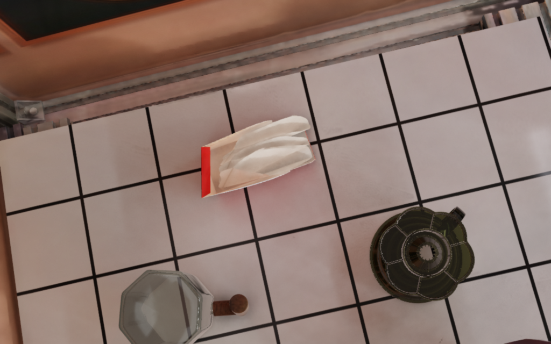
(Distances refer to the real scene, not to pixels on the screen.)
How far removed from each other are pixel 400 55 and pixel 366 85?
5.8cm

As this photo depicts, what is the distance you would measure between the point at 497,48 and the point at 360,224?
0.28 m

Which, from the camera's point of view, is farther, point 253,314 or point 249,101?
point 249,101

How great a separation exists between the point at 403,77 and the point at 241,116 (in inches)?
8.13

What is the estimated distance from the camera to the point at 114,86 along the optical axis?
853 millimetres

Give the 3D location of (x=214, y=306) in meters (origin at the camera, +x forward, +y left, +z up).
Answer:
(0.705, 0.069, -0.151)

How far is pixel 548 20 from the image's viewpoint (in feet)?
2.63

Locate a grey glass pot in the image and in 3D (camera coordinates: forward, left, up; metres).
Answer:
[145, 310], at (0.648, 0.134, -0.144)

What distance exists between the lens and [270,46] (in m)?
0.85

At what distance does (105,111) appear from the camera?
84.7 centimetres

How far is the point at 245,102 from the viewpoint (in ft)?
2.56

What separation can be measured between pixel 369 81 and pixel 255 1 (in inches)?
6.65

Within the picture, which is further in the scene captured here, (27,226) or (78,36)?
(27,226)

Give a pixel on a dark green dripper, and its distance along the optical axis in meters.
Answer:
(438, 280), 0.654 meters

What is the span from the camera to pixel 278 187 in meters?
0.76

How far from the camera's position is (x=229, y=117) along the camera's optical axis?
77.8 centimetres

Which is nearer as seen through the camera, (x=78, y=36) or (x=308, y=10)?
(x=78, y=36)

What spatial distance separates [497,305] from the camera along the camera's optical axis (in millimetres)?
715

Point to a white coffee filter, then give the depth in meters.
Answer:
(273, 160), 0.716 meters

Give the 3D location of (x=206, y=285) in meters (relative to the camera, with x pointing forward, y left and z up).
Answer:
(0.742, 0.082, -0.135)
